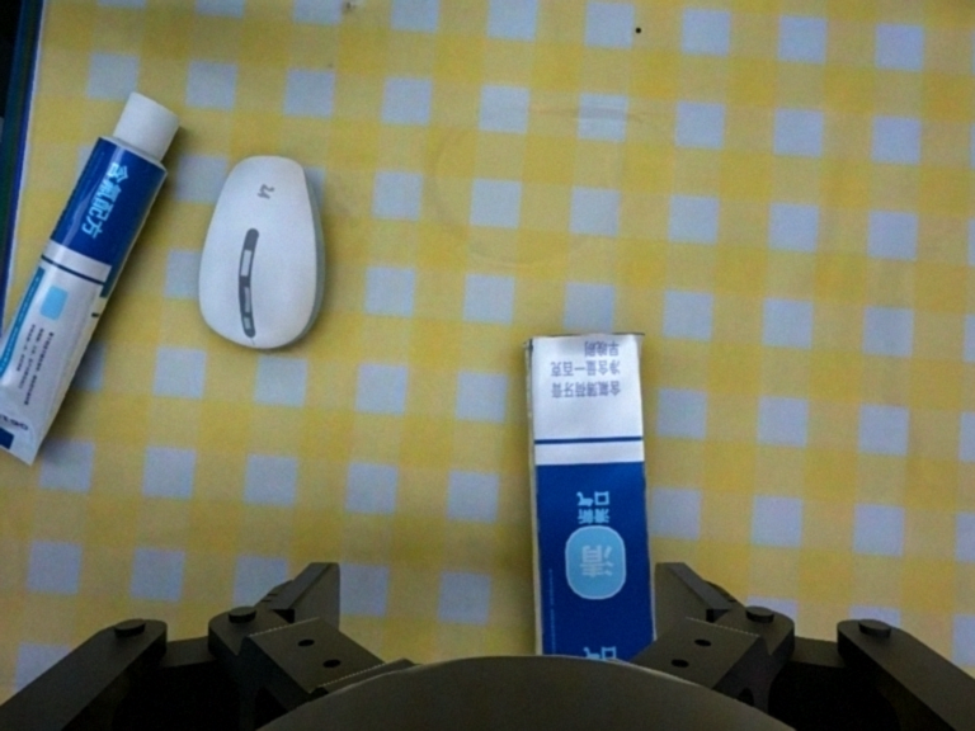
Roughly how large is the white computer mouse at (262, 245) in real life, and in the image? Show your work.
Real size: about 10.1 cm
Opposite edges: (262, 156), (262, 349)
Size in the image = 349 - 156 = 193 px
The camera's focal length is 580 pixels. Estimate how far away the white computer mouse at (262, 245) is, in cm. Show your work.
Depth = focal length * real size / size in the image = 580 * 10.1 / 193 = 30.4 cm
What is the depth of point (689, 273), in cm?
32.4
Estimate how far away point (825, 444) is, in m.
0.318
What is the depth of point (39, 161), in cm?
32.4
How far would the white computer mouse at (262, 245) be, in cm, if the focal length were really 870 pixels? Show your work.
Depth = focal length * real size / size in the image = 870 * 10.1 / 193 = 45.5 cm
